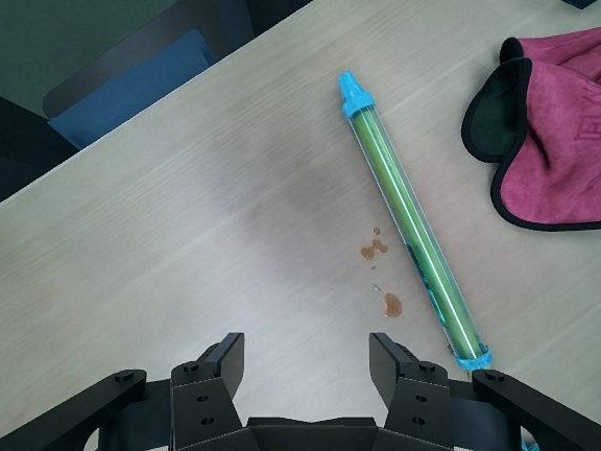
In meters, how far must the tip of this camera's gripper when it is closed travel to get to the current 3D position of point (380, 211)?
0.179

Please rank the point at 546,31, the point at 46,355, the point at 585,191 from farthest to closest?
the point at 546,31 → the point at 46,355 → the point at 585,191

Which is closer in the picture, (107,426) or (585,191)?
(107,426)

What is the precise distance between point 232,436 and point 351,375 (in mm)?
248

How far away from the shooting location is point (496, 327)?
0.262 m

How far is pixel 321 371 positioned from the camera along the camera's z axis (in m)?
0.260

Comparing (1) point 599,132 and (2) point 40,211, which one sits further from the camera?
(2) point 40,211

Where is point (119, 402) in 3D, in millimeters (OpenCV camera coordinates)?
(-49, 48, 73)

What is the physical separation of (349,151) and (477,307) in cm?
20.2

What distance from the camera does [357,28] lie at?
28.6 cm

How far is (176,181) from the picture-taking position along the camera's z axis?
275 mm

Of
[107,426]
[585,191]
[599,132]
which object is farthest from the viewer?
[585,191]

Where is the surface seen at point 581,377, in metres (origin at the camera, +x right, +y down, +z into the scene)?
(0.275, 0.148, 0.258)

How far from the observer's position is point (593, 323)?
262 mm

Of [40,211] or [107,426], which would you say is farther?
[40,211]

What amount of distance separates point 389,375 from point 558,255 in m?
0.282

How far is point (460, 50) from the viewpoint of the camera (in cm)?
28.3

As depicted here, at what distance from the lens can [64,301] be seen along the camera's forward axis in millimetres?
267

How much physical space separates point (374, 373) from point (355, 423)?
66mm

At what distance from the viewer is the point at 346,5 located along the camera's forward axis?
0.944ft

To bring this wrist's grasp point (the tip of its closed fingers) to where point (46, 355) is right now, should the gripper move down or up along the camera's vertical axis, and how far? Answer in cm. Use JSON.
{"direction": "down", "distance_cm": 6.5}

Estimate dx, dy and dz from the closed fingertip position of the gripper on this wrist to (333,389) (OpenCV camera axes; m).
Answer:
(0.029, 0.097, 0.128)

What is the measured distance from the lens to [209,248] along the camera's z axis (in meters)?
0.270

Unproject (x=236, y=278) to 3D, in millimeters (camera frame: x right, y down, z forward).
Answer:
(-64, 53, 267)

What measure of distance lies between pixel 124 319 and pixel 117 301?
2.0cm

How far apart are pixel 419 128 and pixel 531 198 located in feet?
0.415

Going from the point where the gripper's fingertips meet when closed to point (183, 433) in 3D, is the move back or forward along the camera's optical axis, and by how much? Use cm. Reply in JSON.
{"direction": "back", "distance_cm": 8.0}
